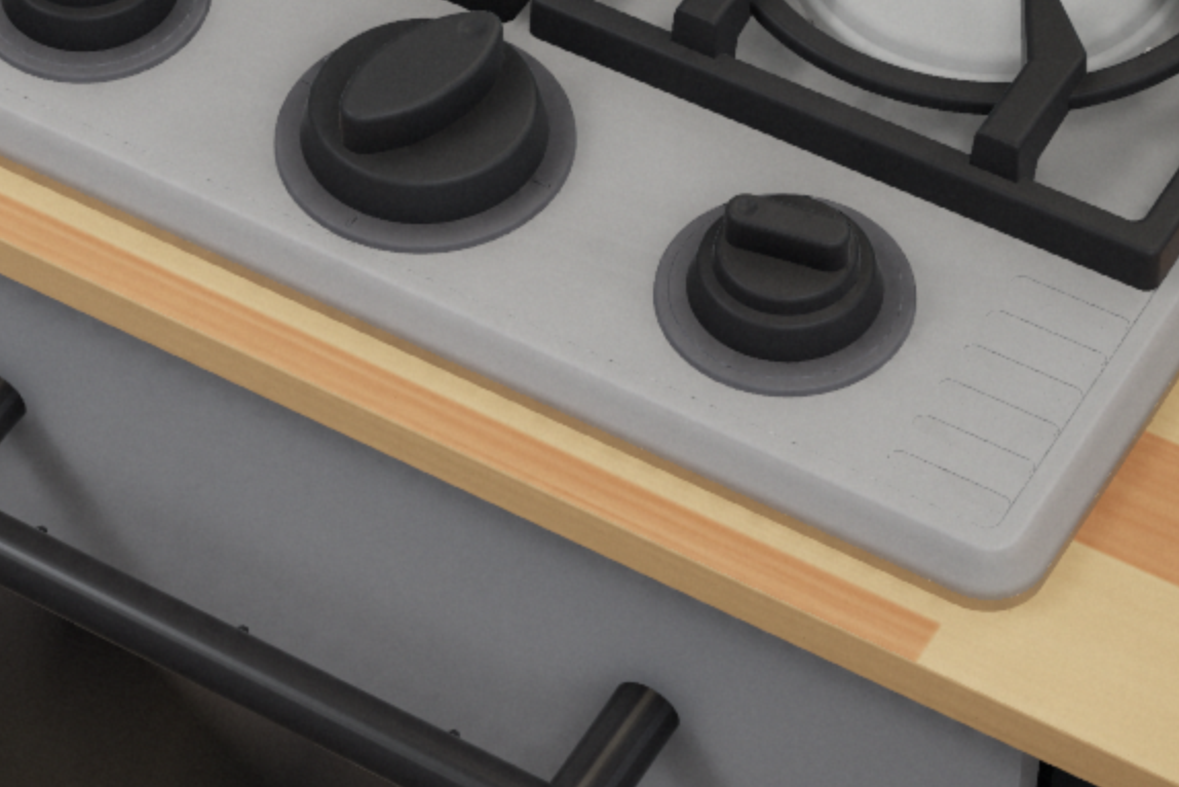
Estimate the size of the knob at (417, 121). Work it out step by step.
Physical span ≈ 4.8 cm
Edges: (300, 138), (546, 103)
Span in the image = √((546 - 300)² + (138 - 103)²) = 248 px
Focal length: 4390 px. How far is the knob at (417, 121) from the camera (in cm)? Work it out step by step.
Depth = focal length × physical span / span in the image = 4390 × 4.8 / 248 = 85.0 cm
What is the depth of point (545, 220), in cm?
83.5
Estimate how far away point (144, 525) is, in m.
0.914
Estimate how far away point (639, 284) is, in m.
0.823
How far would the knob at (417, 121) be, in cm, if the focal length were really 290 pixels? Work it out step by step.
Depth = focal length × physical span / span in the image = 290 × 4.8 / 248 = 5.6 cm
